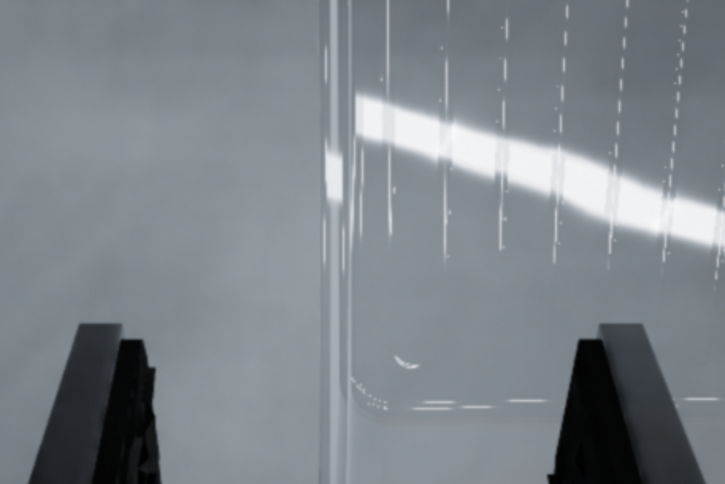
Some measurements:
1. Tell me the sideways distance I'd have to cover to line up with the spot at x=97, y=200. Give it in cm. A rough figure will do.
Close to 4 centimetres to the left.
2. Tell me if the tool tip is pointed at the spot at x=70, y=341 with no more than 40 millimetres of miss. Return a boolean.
false
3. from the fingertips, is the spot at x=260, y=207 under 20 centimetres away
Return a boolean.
true
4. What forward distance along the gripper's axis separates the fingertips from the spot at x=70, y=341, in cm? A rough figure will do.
Roughly 7 centimetres.
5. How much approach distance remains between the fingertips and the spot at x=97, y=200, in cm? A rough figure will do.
Around 8 centimetres forward.
